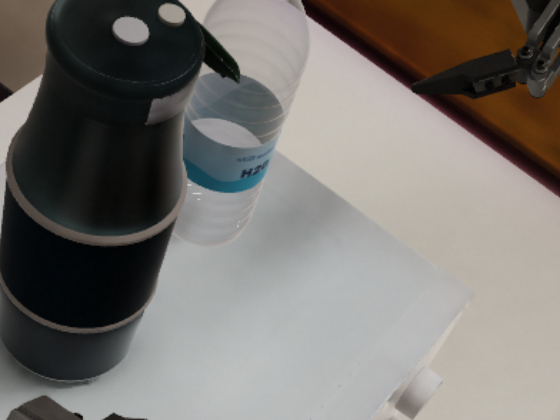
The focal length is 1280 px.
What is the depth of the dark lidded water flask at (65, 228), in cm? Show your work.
True span ~ 8.9 cm
Opposite edges: (3, 211), (164, 256)
Span in pixels = sqrt((164 - 3)**2 + (256 - 211)**2) = 167 px
Depth = focal length * true span / span in pixels = 1280 * 8.9 / 167 = 68.2 cm
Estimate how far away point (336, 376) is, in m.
0.836
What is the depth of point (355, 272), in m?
0.888
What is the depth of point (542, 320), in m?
1.266
